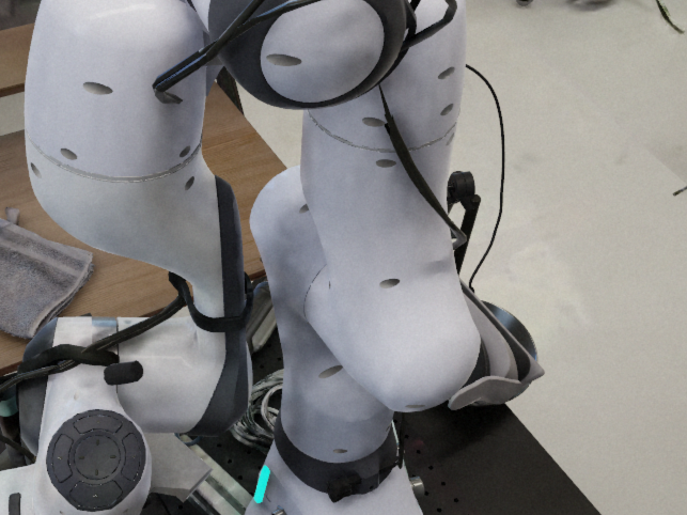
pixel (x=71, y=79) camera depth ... 0.56 metres
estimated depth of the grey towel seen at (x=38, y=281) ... 1.39 metres
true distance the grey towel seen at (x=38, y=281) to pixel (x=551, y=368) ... 1.32 metres
